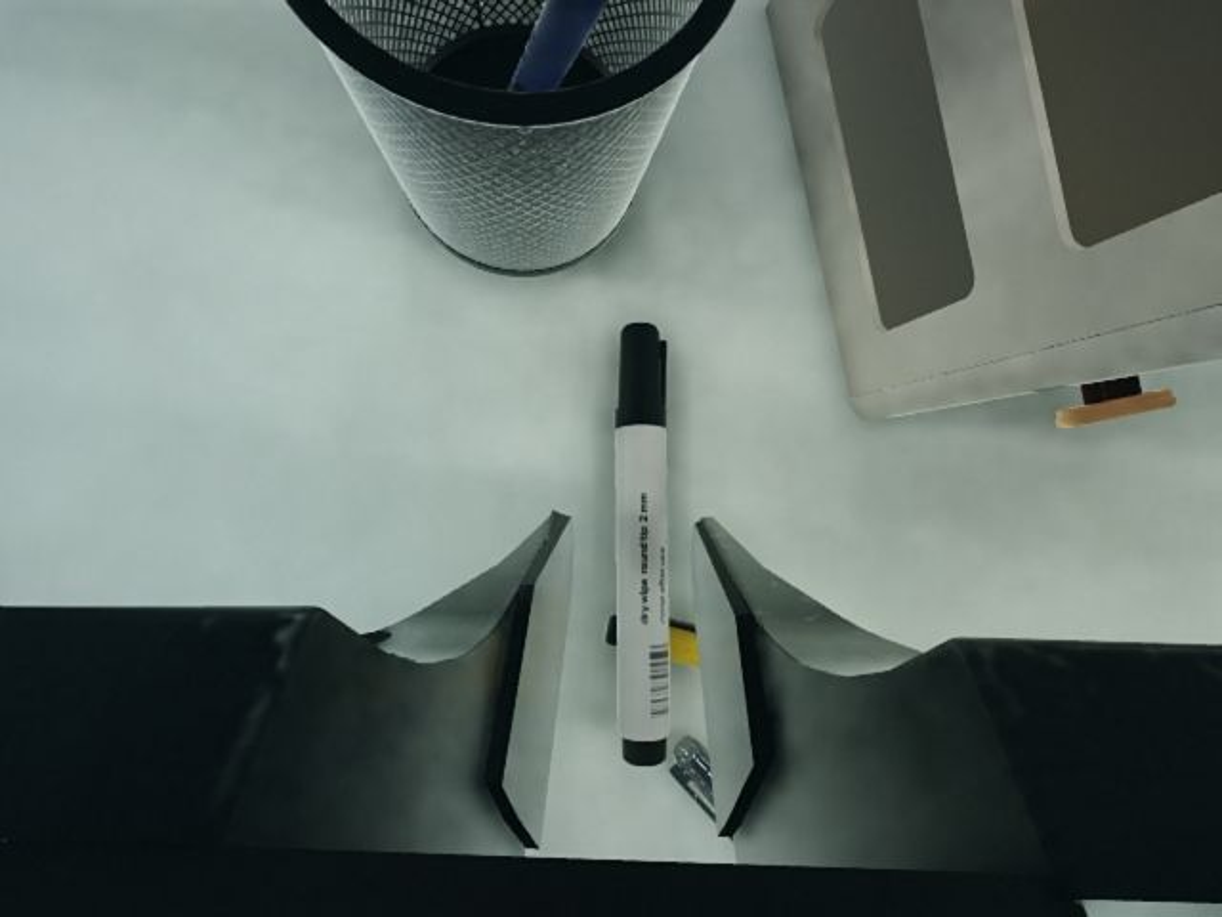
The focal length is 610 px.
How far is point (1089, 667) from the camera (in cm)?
3.2
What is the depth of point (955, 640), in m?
0.035
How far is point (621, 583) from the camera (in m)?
0.179
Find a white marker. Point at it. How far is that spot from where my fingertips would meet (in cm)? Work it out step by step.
Where the fingertips would meet: at (630, 511), depth ≈ 14.4 cm
White marker: at (638, 524), depth ≈ 17.8 cm
Ahead = object depth - fingertip depth = 17.8 - 14.4 = 3.4 cm
Right of the fingertips ≈ 0.4 cm
Down from the fingertips ≈ 0.7 cm
Total distance = √(ahead² + right² + down²) = √(3.4² + 0.4² + 0.7²) = 3.5 cm
